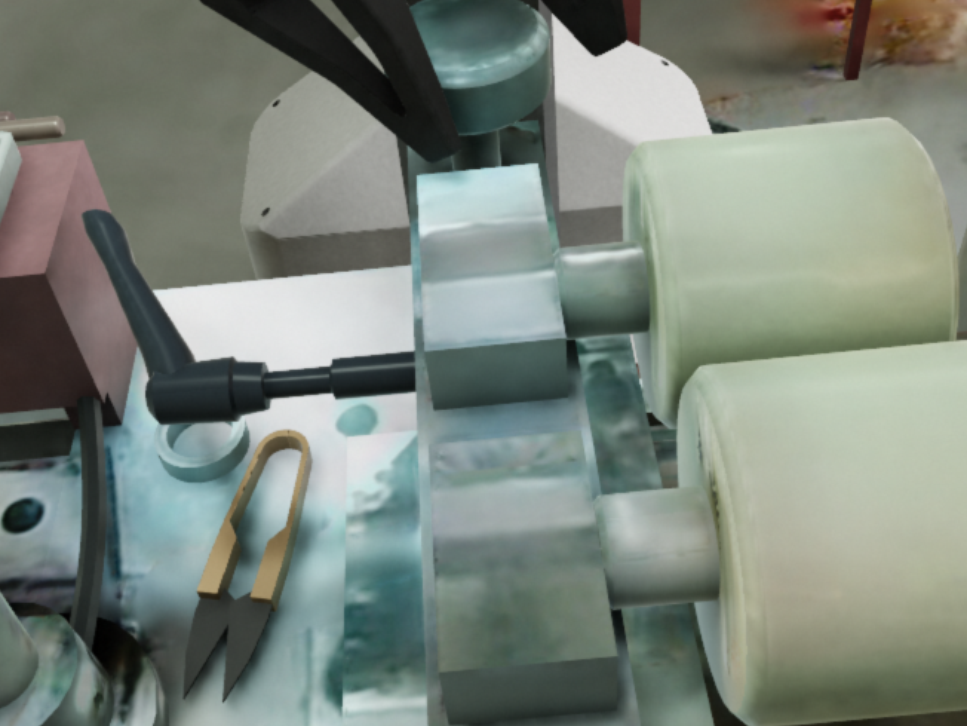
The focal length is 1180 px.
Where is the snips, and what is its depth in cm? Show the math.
Location: (241, 622)
Edges: (209, 554), (286, 580)
Span in the image = sqrt((286 - 209)**2 + (580 - 554)**2) = 81 px
Real span ~ 2.7 cm
Distance from the camera = focal length * real span / span in the image = 1180 * 2.7 / 81 = 39.3 cm
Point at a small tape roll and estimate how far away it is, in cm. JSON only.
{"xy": [221, 459], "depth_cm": 41.4}
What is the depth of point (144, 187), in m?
1.79
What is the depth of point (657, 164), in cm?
25.9
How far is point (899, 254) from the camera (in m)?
0.24
